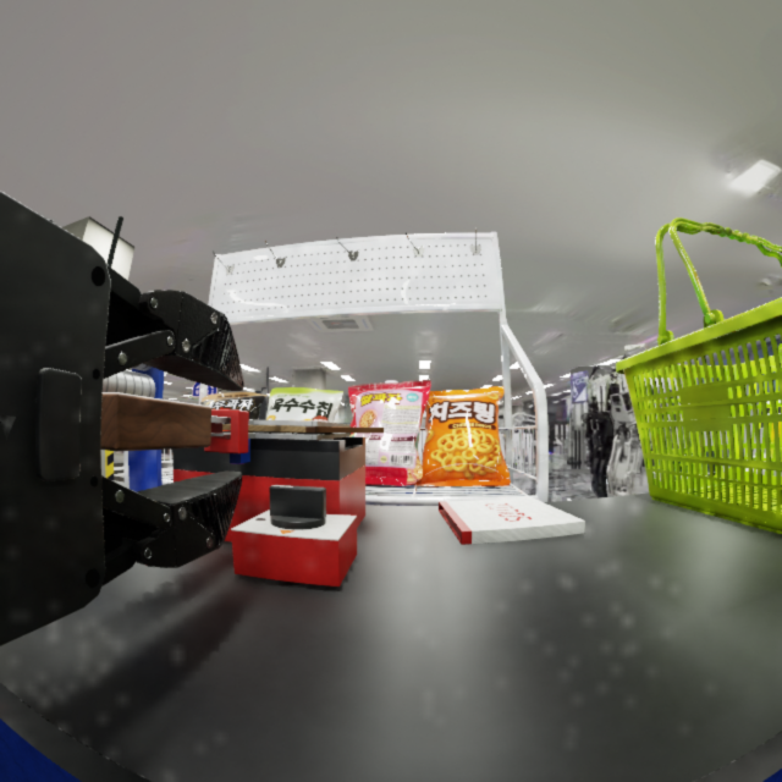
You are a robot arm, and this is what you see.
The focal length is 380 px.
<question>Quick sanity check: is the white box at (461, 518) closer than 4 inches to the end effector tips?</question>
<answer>no</answer>
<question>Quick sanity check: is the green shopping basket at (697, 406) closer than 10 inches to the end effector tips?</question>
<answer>no</answer>
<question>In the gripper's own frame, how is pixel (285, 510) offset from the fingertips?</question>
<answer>right by 0.4 inches, down by 2.1 inches and forward by 2.0 inches</answer>
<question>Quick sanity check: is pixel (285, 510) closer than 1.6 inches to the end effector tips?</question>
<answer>no</answer>
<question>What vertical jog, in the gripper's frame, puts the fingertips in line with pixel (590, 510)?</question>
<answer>down by 3.8 inches</answer>
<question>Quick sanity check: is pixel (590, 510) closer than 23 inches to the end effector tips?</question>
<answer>yes</answer>
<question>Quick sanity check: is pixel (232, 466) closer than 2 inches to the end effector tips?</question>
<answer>no</answer>
